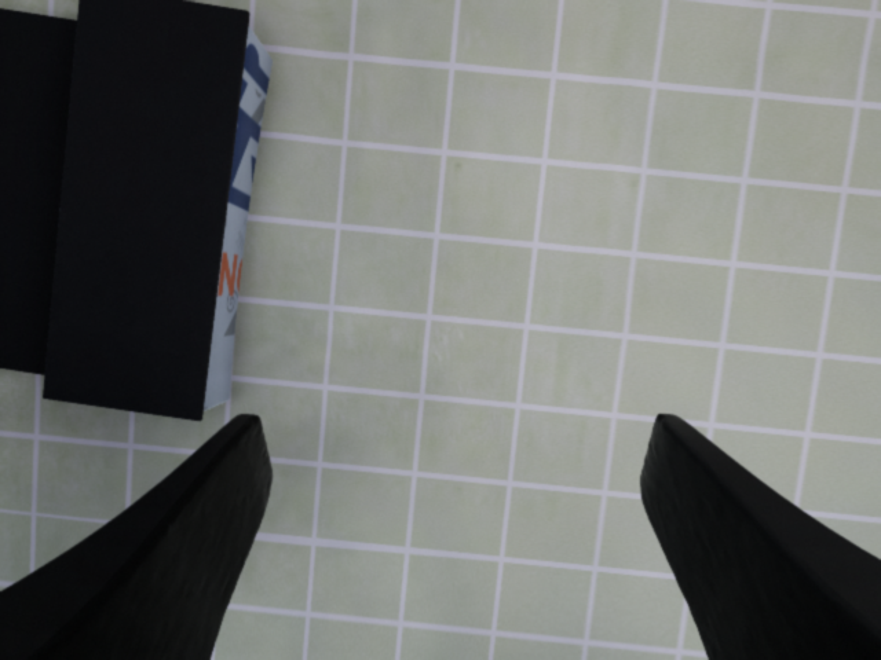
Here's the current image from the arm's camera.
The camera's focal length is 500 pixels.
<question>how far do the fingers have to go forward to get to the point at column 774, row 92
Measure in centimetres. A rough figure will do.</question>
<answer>Roughly 17 centimeters ahead of the tips.</answer>
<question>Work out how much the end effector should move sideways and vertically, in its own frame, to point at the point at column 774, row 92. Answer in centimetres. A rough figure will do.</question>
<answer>Aligning the claw with the point at column 774, row 92 in the tool frame takes 15 centimeters right and 6 centimeters up.</answer>
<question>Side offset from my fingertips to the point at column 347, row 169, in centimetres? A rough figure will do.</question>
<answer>About 5 centimeters left, I think.</answer>
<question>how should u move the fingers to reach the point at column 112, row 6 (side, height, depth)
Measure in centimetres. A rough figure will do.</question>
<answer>13 centimeters left, 10 centimeters up and 15 centimeters forward to reach the point at column 112, row 6.</answer>
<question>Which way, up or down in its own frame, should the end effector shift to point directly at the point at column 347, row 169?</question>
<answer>In the tool frame, pointing straight at the point at column 347, row 169 requires the gripper to move up.</answer>
